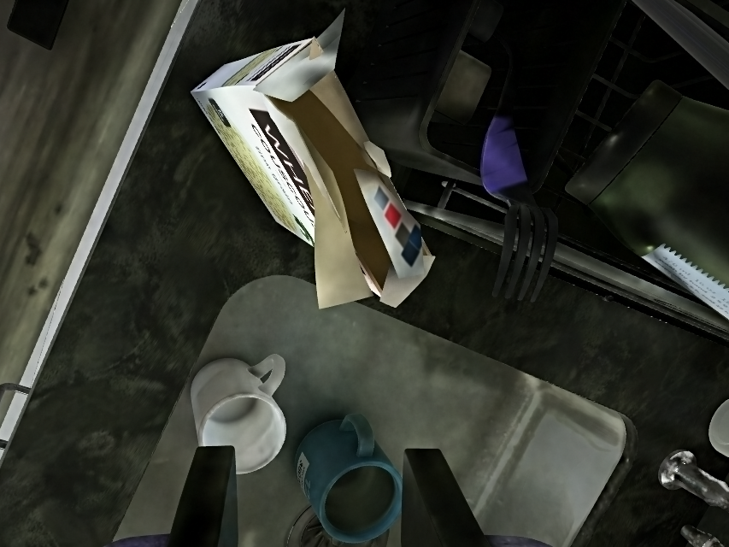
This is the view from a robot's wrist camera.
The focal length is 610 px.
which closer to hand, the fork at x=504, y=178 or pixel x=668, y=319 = The fork at x=504, y=178.
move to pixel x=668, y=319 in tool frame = Right by 27.1 cm / down by 4.4 cm / forward by 32.5 cm.
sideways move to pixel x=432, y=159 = Right by 5.4 cm.
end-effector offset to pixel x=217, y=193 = Left by 5.1 cm / up by 4.9 cm / forward by 27.0 cm.
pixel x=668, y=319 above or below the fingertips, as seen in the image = Above.
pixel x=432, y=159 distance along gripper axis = 14.9 cm.
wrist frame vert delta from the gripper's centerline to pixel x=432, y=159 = Up by 6.8 cm.
